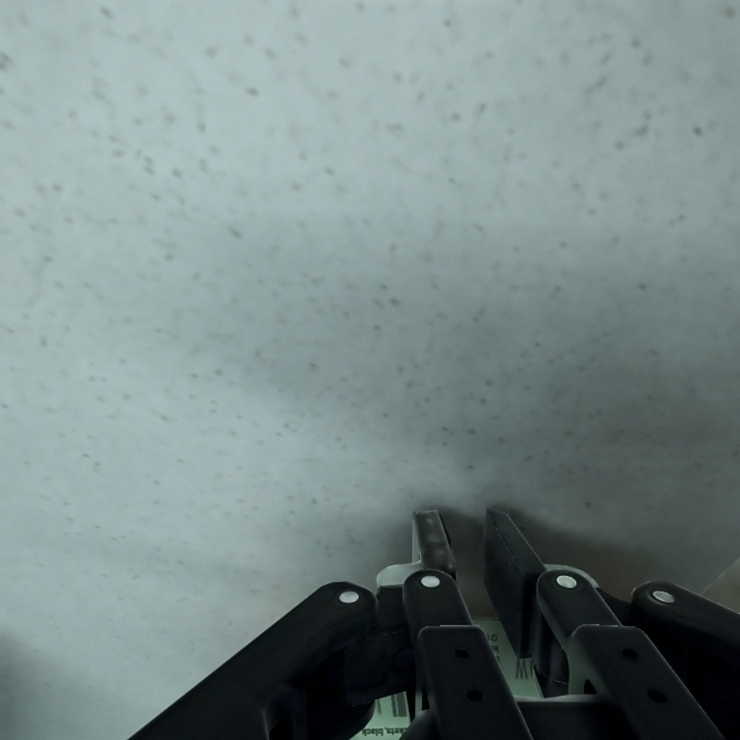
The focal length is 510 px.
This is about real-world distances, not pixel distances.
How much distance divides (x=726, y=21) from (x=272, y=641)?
15.4 cm

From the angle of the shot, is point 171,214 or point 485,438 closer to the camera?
point 171,214

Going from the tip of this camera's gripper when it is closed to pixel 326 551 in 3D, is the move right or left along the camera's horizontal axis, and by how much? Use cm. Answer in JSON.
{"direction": "left", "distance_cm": 4.3}

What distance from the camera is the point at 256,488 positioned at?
0.164 m

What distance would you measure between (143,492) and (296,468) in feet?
0.164

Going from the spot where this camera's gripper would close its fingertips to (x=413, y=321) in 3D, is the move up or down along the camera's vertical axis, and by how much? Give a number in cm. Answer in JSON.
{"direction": "up", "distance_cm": 6.7}

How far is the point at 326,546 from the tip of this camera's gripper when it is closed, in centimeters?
4.6

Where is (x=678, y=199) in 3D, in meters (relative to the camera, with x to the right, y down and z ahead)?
(0.075, -0.041, 0.124)

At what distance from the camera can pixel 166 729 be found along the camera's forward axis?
7.4 cm

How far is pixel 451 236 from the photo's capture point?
128mm

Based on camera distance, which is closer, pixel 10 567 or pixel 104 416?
pixel 104 416

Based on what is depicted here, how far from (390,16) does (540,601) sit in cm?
12.9

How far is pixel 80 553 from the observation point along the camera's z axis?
17.6cm

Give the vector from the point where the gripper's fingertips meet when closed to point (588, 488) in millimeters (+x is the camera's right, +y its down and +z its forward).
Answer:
(42, -16, 5)

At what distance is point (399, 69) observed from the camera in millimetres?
111

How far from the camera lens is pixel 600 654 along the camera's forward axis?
0.085 meters

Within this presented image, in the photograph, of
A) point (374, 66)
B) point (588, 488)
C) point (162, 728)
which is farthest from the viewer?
point (588, 488)

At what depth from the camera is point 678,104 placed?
11.5 centimetres

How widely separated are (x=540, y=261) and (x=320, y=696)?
0.368 feet

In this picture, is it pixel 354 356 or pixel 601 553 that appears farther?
pixel 601 553

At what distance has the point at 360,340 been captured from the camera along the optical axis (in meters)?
0.140

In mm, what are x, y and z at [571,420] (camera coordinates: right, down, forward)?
(60, 15, 153)

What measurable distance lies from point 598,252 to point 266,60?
0.090m

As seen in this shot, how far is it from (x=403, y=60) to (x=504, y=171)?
33mm

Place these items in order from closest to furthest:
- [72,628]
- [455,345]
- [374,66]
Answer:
[374,66] < [455,345] < [72,628]

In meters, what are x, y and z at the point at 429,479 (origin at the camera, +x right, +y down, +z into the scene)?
(0.019, 0.035, 0.163)

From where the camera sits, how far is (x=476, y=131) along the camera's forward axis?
117 mm
